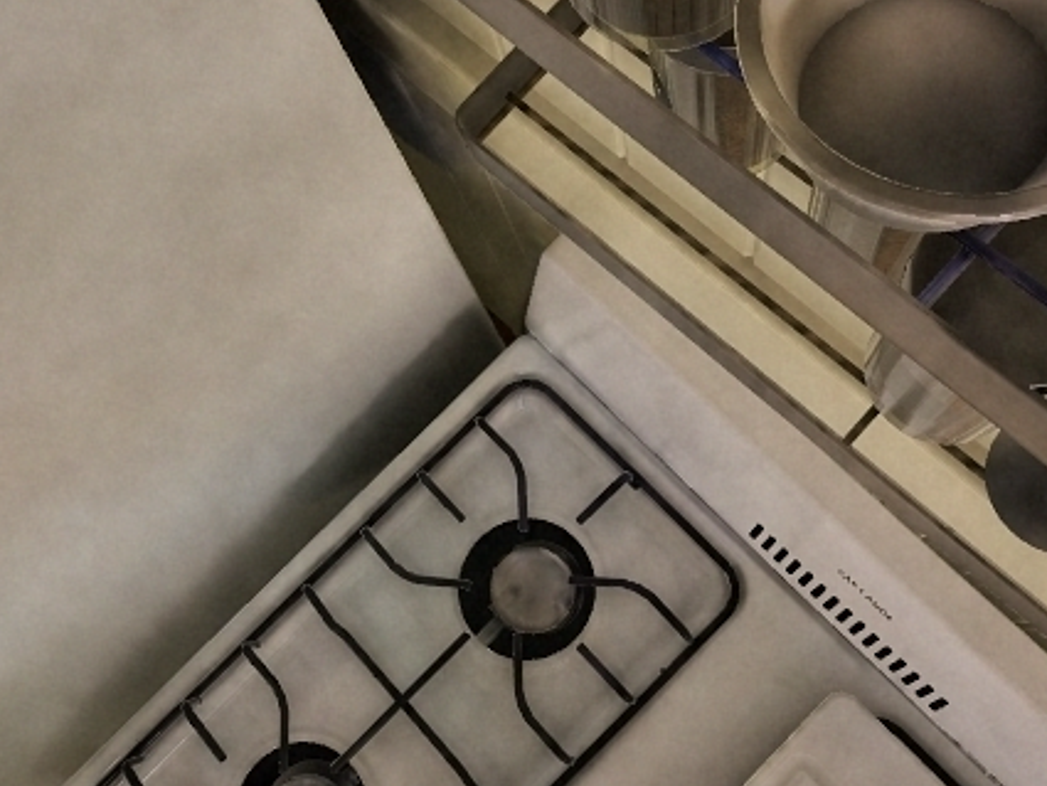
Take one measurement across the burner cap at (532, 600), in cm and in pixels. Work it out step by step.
Real size ≈ 6.1 cm
Opposite edges: (532, 546), (532, 633)
Size in pixels = 633 - 546 = 87 px
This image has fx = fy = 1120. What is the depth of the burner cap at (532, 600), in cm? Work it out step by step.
Distance from the camera = focal length * real size / size in pixels = 1120 * 6.1 / 87 = 78.5 cm
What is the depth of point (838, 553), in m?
0.70
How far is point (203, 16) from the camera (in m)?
0.45
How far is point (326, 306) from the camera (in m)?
0.70
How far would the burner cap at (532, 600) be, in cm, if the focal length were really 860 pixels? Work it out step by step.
Distance from the camera = focal length * real size / size in pixels = 860 * 6.1 / 87 = 60.3 cm
